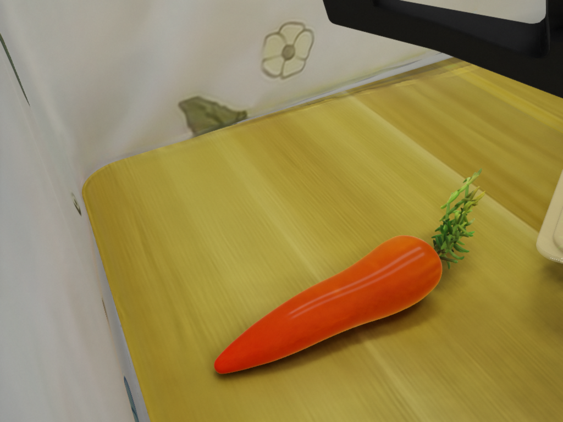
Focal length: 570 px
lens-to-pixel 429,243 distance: 41.2 cm.
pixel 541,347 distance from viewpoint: 33.3 cm.
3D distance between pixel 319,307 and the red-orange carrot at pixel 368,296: 3.0 cm.
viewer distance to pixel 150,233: 44.5 cm.
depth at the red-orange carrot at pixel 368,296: 33.3 cm.
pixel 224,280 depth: 39.8 cm.
